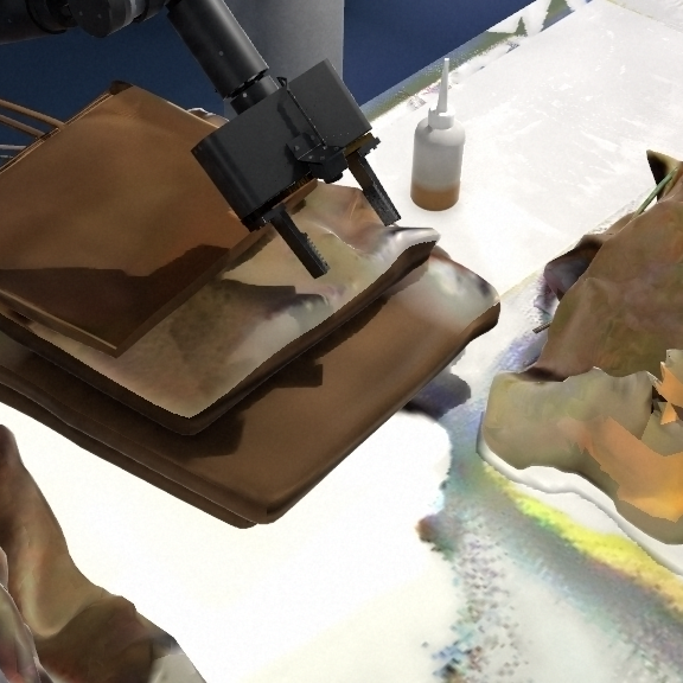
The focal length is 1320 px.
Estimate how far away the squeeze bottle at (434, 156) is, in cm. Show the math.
Physical span ≈ 5.6 cm
Opposite edges: (412, 155), (463, 159)
Span in pixels = √((463 - 412)² + (159 - 155)²) = 51 px
Distance from the camera = focal length · physical span / span in pixels = 1320 · 5.6 / 51 = 144.9 cm
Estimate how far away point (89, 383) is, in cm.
119.9
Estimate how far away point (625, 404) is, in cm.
117.7
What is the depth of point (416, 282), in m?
1.27
